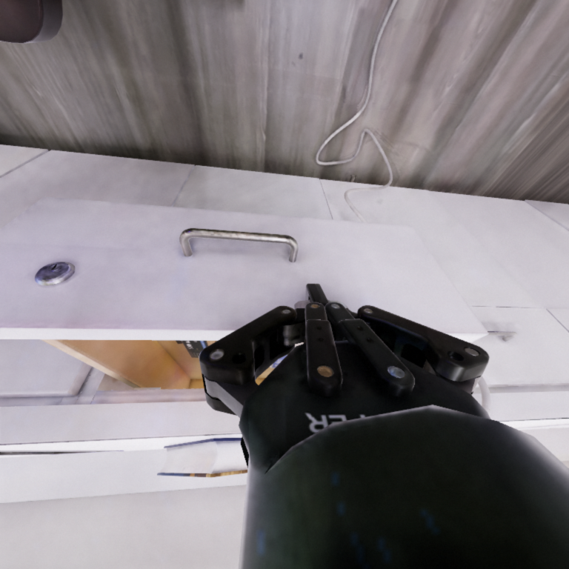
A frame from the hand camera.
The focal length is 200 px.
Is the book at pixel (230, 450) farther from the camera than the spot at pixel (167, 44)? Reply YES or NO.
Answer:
NO
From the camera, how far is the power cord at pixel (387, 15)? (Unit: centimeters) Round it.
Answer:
approx. 54 centimeters
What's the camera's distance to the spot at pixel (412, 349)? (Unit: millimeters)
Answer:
approx. 115 millimeters
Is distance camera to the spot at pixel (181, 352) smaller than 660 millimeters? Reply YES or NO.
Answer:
YES
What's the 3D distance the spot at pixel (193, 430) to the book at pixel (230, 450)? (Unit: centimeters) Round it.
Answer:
approx. 8 centimeters
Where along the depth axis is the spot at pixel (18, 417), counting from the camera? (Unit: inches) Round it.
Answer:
approx. 10 inches
